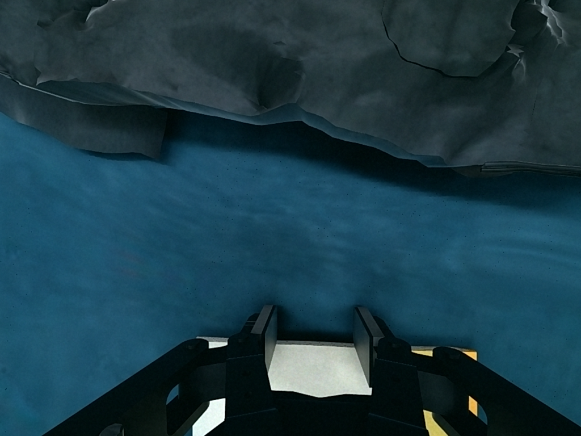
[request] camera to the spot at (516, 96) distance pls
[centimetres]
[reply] 8.8
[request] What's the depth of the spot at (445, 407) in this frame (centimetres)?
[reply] 8.9
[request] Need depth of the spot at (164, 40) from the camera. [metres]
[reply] 0.097
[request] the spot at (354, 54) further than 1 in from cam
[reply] yes
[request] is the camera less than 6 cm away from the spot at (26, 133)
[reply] no
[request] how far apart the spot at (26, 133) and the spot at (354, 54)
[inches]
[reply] 7.8
